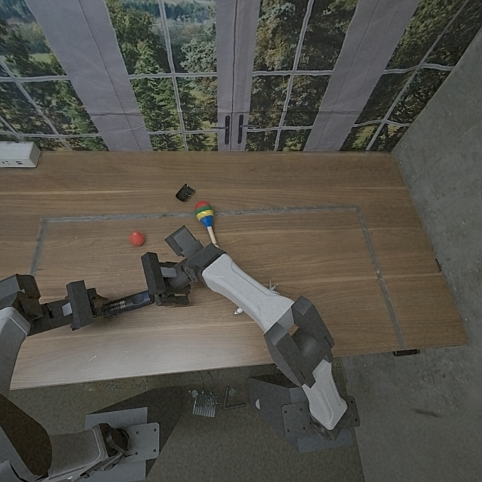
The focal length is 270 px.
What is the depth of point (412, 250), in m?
0.94
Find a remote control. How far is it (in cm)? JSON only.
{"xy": [133, 303], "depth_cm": 74.5}
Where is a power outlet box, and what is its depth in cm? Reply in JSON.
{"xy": [17, 152], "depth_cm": 87.4}
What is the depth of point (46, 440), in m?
0.35
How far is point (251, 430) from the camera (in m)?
1.41
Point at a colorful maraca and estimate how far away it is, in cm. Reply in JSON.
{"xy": [203, 209], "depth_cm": 84.9}
